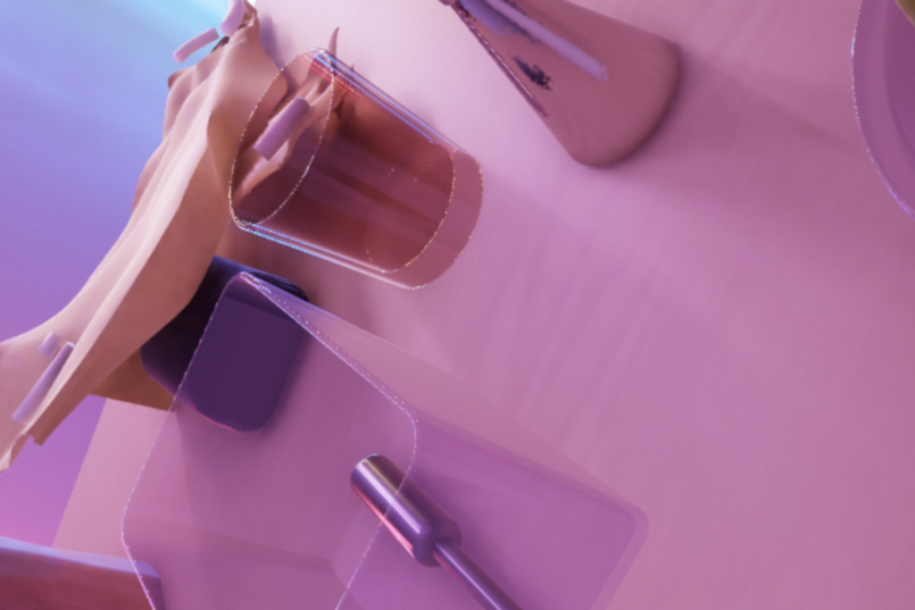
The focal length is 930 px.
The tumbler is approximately 6.1 cm in width.
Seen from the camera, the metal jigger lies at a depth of 28.4 cm.
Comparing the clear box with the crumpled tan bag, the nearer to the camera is the clear box.
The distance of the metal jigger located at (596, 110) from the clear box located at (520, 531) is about 14.0 cm.
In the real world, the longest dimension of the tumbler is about 9.6 cm.
